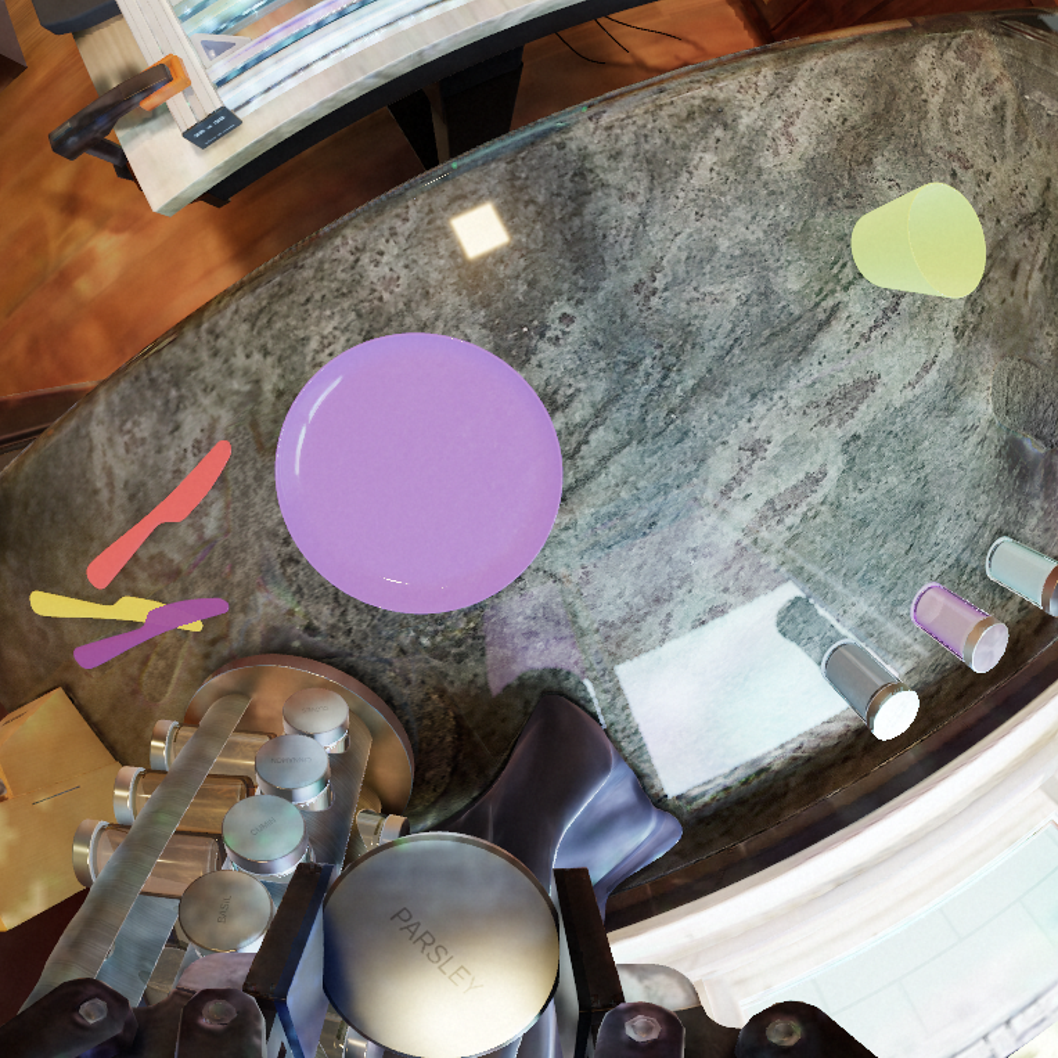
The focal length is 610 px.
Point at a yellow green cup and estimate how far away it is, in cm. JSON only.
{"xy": [918, 231], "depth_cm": 32.2}
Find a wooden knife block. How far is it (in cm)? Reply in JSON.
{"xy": [42, 806], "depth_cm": 36.7}
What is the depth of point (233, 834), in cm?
26.0
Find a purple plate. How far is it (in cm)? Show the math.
Location: (377, 459)
Edges: (275, 472), (561, 472)
Apparent size = 561 − 275 = 286 px
Physical size ≈ 18.8 cm
Distance from the camera = focal length × physical size / apparent size = 610 × 18.8 / 286 = 40.1 cm
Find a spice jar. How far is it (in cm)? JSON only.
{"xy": [297, 777], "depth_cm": 31.2}
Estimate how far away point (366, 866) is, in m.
0.094
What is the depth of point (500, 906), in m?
0.090
